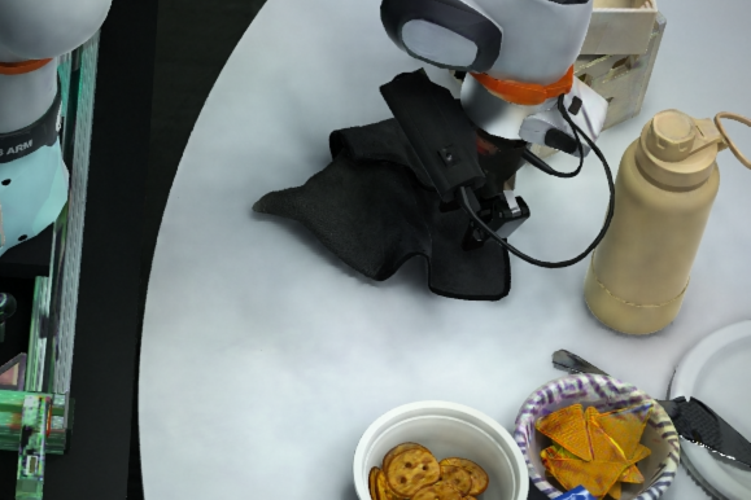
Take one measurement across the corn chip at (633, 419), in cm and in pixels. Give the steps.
Actual span ≈ 4.9 cm
Edges: (612, 438), (653, 403)
Span in pixels = √((653 - 612)² + (438 - 403)²) = 54 px
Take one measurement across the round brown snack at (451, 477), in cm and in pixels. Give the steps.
Actual span ≈ 3.1 cm
Edges: (441, 473), (471, 486)
Span in pixels = √((471 - 441)² + (486 - 473)²) = 33 px
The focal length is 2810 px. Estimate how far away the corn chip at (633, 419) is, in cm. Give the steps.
Distance from the camera = focal length × actual span / span in pixels = 2810 × 4.9 / 54 = 255.0 cm
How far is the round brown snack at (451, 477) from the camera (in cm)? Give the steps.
Distance from the camera = focal length × actual span / span in pixels = 2810 × 3.1 / 33 = 264.0 cm
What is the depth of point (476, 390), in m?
2.59
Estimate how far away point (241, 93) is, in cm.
277.5
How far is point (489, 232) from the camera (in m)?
2.45
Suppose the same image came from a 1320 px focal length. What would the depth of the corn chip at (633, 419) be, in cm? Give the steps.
Distance from the camera = focal length × actual span / span in pixels = 1320 × 4.9 / 54 = 119.8 cm
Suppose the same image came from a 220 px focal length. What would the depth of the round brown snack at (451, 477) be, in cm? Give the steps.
Distance from the camera = focal length × actual span / span in pixels = 220 × 3.1 / 33 = 20.7 cm
